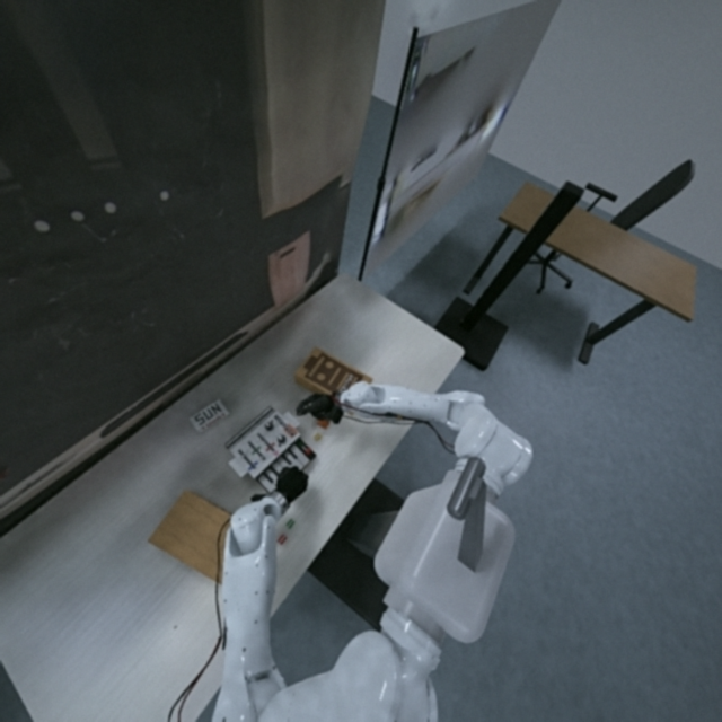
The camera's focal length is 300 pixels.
Depth to the calendar at (x=203, y=416), please. In cm, please.
around 104.2 centimeters
Depth to the wooden box at (x=300, y=376), please. In cm, please.
around 112.7 centimeters
Depth to the point at (x=23, y=421), please. In cm, please.
around 71.8 centimeters
Depth to the point at (x=102, y=73), please. In cm, please.
around 47.8 centimeters
Depth to the point at (x=331, y=371), please. In cm, please.
around 115.3 centimeters
Depth to the point at (x=244, y=175), please. In cm, please.
around 79.4 centimeters
